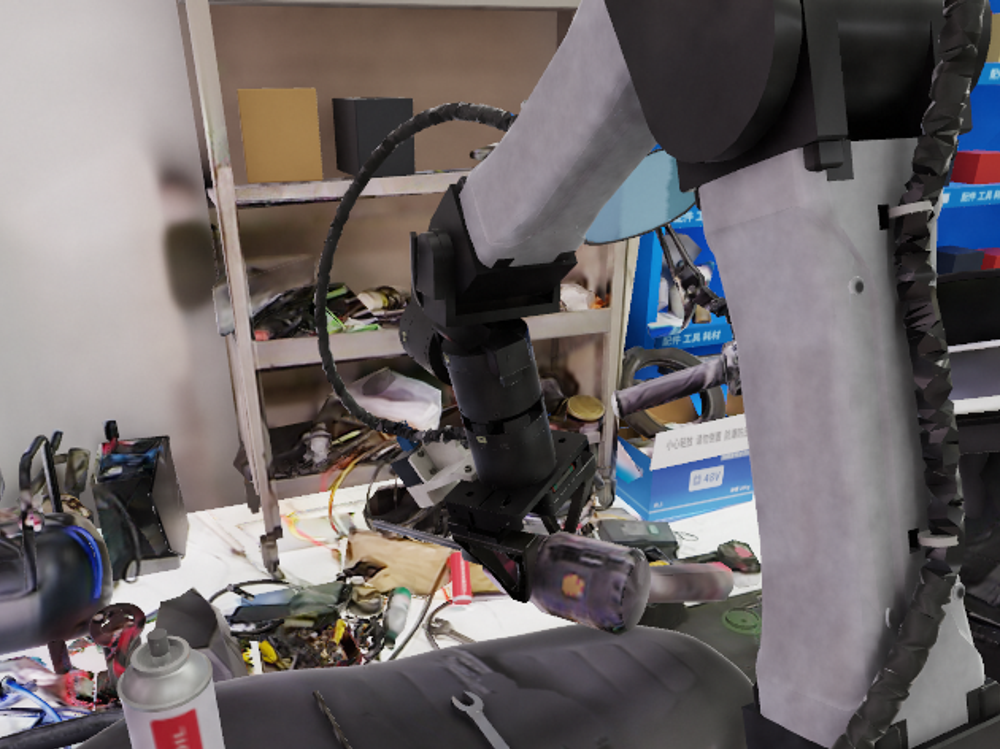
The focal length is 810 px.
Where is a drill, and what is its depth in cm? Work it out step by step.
Pixel: (586, 591)
Edge pixels: (613, 634), (630, 547)
Span in the image = sqrt((630 - 613)**2 + (634 - 547)**2) = 89 px
True span ~ 6.2 cm
Depth = focal length * true span / span in the image = 810 * 6.2 / 89 = 56.4 cm
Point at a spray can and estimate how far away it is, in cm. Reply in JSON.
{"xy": [183, 725], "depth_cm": 46.1}
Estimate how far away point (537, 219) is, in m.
0.417
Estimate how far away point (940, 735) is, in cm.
27.0
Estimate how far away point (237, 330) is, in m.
2.059
